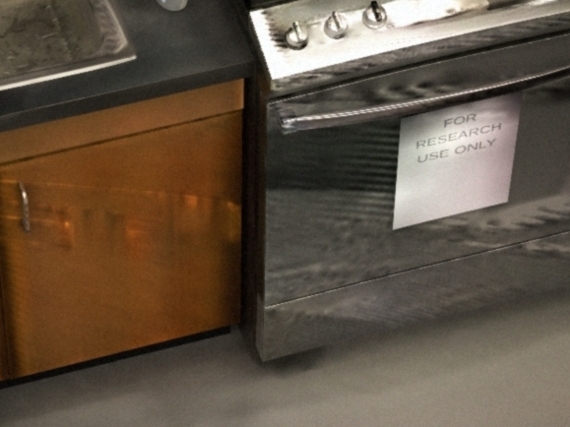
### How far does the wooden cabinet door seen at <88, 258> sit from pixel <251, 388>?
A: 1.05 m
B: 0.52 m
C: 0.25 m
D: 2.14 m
B: 0.52 m

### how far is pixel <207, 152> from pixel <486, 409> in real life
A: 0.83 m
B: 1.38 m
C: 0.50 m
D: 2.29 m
A: 0.83 m

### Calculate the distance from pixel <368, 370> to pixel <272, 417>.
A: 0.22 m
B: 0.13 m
A: 0.22 m

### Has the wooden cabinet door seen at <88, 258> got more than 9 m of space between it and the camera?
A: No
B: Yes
A: No

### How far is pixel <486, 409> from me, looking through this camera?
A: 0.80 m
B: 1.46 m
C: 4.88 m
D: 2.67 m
C: 4.88 m

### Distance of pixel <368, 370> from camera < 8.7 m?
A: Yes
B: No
A: Yes

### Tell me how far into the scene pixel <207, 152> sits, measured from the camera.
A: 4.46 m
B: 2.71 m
A: 4.46 m

